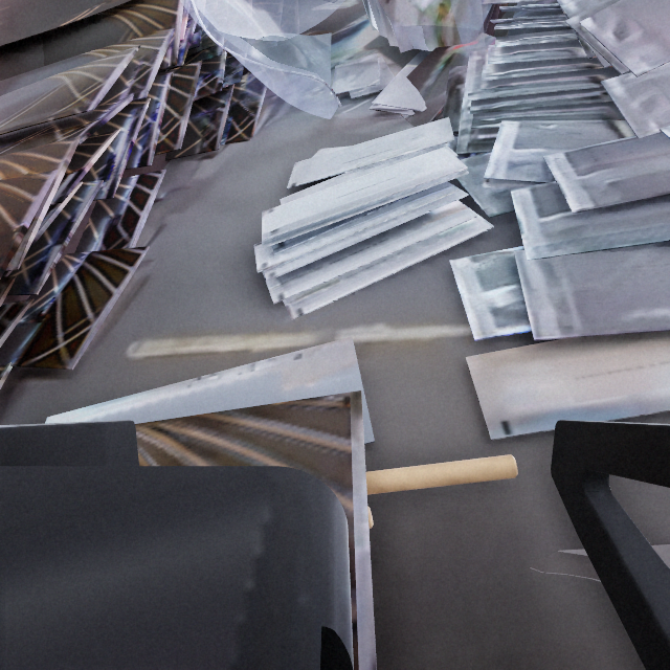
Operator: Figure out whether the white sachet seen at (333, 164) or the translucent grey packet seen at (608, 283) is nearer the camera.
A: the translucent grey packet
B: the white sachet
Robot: A
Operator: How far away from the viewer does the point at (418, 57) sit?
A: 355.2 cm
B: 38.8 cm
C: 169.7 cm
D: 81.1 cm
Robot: B
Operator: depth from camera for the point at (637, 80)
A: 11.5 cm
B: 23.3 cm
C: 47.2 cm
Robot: B
